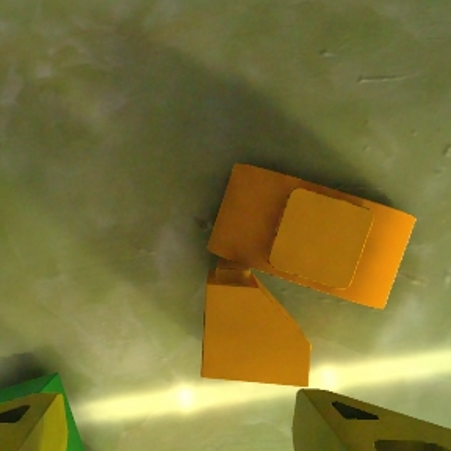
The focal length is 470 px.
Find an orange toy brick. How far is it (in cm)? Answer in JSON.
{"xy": [268, 342], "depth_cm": 13.9}
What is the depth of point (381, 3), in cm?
16.3
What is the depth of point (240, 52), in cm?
16.9
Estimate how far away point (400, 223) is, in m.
0.15
